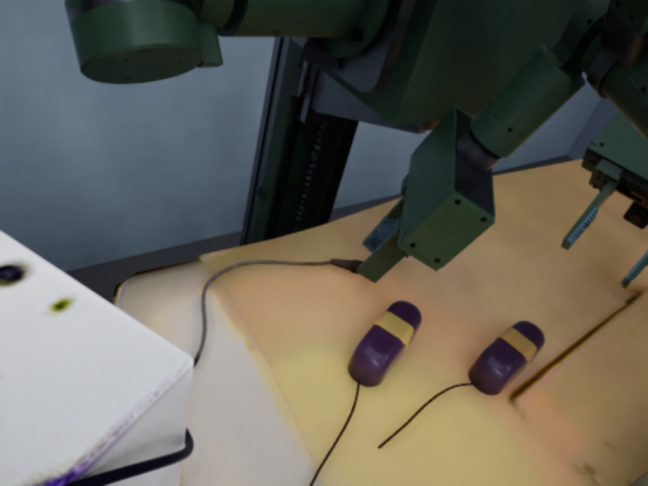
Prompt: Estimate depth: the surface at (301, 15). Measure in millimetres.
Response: 416

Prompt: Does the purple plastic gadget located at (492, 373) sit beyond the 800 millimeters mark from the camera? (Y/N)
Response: N

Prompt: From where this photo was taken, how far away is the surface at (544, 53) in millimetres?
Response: 377

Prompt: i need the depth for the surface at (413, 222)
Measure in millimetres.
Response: 430

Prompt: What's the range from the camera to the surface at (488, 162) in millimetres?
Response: 434

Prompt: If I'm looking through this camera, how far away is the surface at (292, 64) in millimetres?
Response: 735

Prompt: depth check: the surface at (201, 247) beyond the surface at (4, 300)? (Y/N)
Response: Y

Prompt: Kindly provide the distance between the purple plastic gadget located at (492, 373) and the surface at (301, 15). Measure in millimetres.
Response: 347

